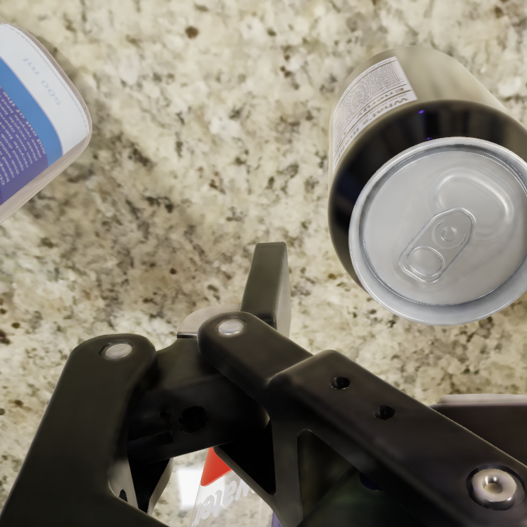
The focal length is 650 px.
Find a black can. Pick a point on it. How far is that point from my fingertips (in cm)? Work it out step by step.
Where the fingertips would meet: at (451, 250), depth: about 17.3 cm
Black can: at (468, 246), depth: about 17.7 cm
Forward = object depth - fingertip depth = 17.7 - 17.3 = 0.4 cm
Right of the fingertips: about 0.5 cm
Down from the fingertips: about -0.1 cm
Distance = sqrt(forward^2 + right^2 + down^2) = sqrt(0.4^2 + 0.5^2 + (-0.1)^2) = 0.6 cm
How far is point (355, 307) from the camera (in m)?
0.325
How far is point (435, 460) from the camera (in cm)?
7.8
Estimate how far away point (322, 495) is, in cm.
10.4
